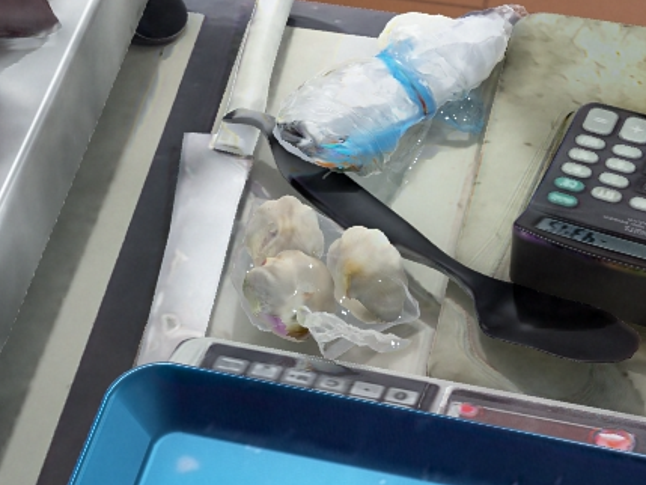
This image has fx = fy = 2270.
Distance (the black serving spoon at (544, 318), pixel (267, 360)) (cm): 15.0
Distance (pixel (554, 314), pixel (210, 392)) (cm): 22.2
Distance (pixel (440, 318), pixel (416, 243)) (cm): 4.7
